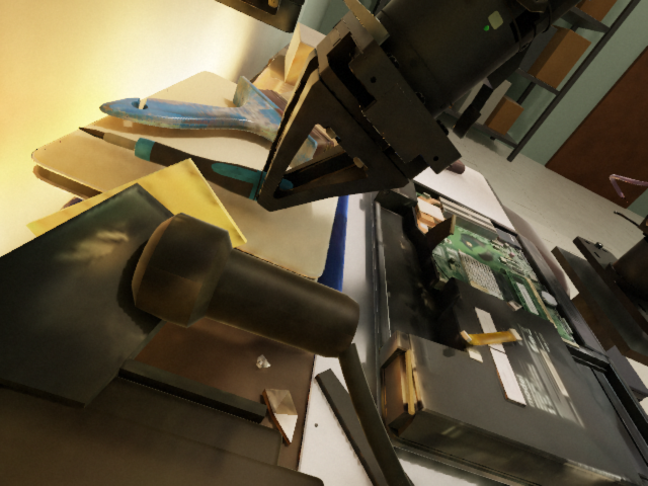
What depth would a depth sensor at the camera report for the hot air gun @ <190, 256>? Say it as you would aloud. Ninety-two millimetres
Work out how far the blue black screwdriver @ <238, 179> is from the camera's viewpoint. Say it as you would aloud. Two hundred nineteen millimetres
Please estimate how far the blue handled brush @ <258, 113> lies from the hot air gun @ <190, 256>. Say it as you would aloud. Two hundred forty-four millimetres
